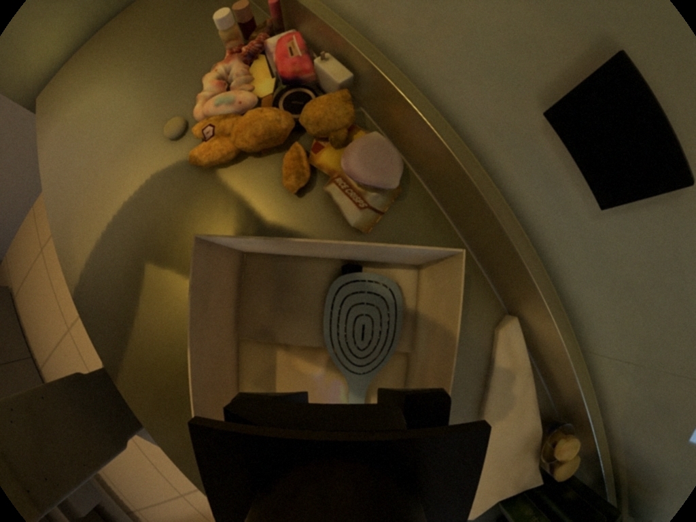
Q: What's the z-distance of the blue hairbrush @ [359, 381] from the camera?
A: 29.6 cm
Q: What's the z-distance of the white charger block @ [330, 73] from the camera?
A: 30.2 cm
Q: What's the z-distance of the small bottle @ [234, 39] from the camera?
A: 32.1 cm
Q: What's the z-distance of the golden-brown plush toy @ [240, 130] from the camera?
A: 31.6 cm
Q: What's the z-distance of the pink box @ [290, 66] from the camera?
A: 31.6 cm
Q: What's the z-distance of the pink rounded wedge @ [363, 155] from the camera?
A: 31.4 cm
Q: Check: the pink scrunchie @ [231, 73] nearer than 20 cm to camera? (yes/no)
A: no
